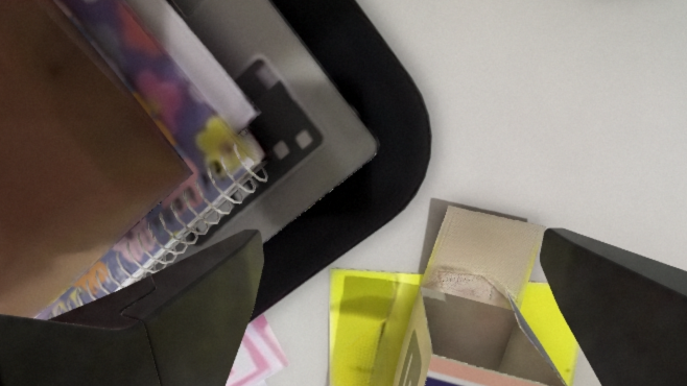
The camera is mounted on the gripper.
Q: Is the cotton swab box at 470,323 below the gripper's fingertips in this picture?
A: Yes.
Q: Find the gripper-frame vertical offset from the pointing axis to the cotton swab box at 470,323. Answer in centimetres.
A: The gripper should go 8.5cm down.
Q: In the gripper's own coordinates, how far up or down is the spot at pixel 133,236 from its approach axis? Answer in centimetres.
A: Shift 2.7cm down.
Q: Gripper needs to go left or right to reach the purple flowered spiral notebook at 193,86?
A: The answer is left.
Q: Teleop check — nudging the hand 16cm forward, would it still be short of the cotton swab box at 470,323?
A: No
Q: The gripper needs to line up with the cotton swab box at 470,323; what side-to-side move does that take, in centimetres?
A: Maybe 4.7cm to the right.
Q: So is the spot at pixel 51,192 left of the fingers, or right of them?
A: Left.
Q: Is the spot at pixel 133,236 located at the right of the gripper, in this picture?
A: No
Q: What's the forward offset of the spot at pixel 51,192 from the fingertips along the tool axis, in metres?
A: 0.048m more.
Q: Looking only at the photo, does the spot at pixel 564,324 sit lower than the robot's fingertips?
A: Yes.
